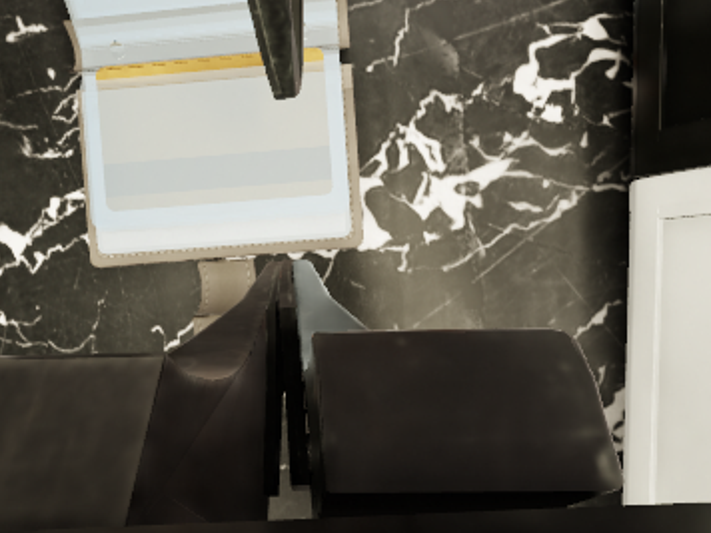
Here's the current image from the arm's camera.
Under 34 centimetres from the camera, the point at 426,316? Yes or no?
Yes
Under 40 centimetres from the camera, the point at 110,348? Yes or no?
Yes
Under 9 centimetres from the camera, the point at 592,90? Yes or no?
No
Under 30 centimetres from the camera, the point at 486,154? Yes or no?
Yes
